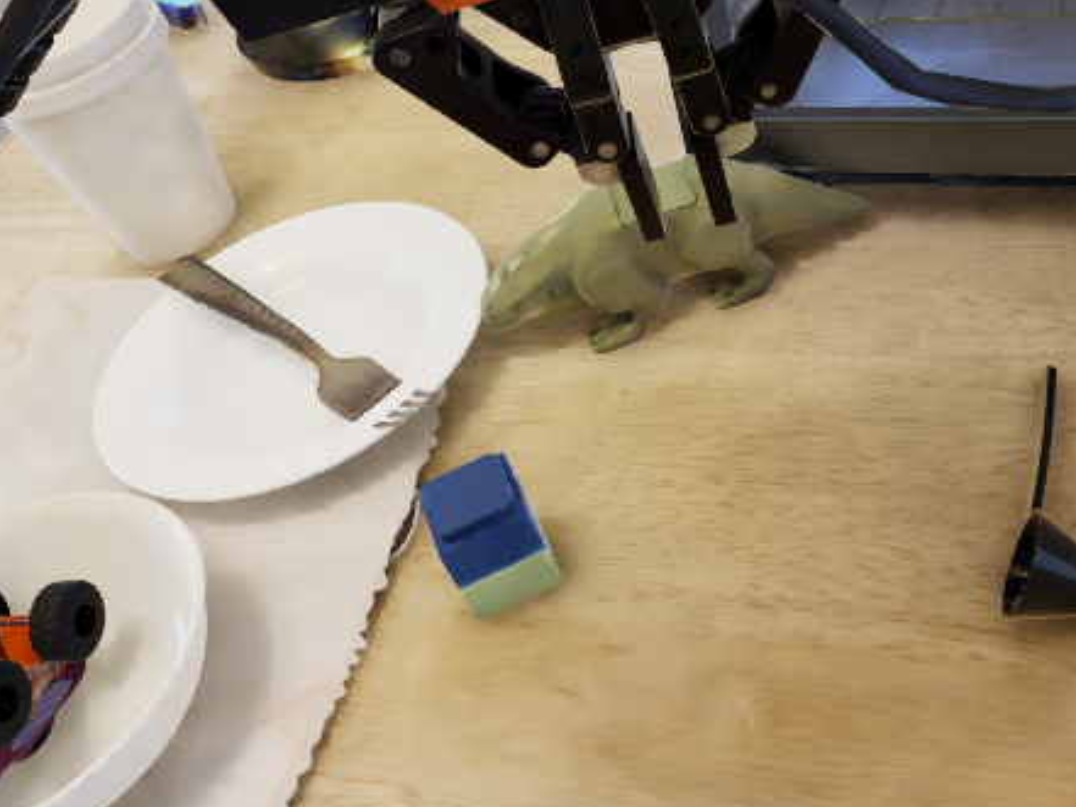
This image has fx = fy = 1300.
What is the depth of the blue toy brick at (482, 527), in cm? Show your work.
Physical size ≈ 3.8 cm
Edge pixels: (455, 468), (502, 570)
Size in the image = √((502 − 455)² + (570 − 468)²) = 112 px
Distance = focal length × physical size ÷ size in the image = 1300 × 3.8 ÷ 112 = 44.1 cm
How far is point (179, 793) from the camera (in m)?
0.417
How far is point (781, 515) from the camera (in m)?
0.452
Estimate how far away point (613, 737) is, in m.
0.403
